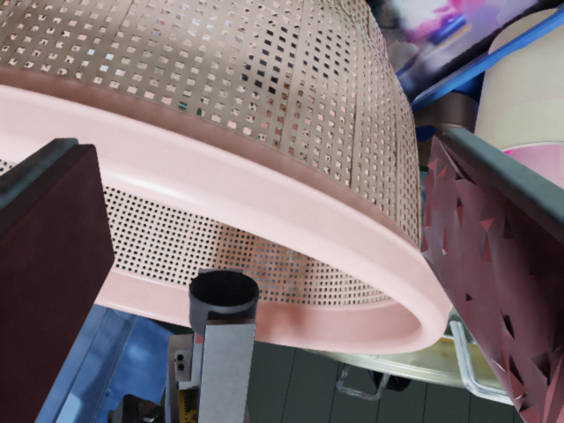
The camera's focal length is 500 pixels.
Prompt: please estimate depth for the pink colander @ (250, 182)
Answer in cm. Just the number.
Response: 16.7

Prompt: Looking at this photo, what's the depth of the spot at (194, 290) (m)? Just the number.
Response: 0.245

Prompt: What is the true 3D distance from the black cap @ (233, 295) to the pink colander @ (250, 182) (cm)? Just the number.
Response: 10.6

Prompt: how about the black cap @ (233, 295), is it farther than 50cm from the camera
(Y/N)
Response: N

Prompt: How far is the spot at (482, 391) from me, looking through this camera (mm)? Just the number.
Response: 396

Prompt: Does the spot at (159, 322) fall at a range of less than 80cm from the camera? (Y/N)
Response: N

